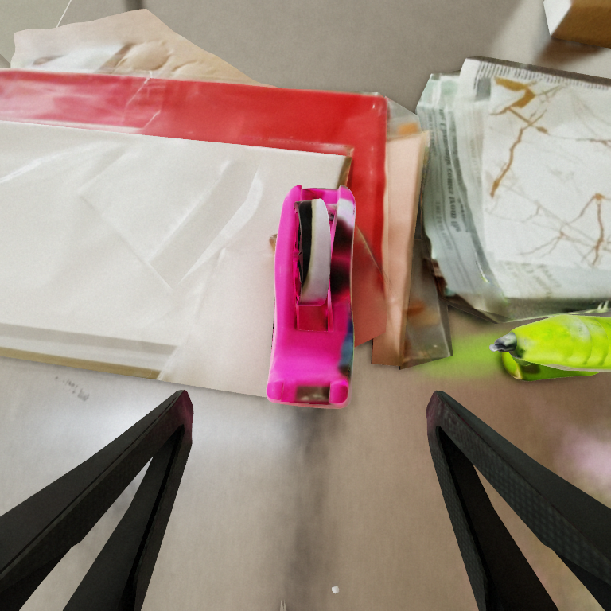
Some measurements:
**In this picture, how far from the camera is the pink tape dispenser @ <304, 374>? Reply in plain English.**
18.5 cm or so.

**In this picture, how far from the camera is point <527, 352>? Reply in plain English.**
17.7 cm or so.

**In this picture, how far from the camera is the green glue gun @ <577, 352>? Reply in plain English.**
16.2 cm or so.

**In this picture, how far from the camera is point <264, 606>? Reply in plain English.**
22.5 cm or so.

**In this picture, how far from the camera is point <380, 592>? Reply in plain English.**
22.7 cm or so.

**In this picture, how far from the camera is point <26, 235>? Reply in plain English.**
30.4 cm or so.

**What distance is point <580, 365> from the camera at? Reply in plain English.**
16.4 cm or so.

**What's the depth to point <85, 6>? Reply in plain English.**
Point <85, 6> sits about 42.6 cm away.

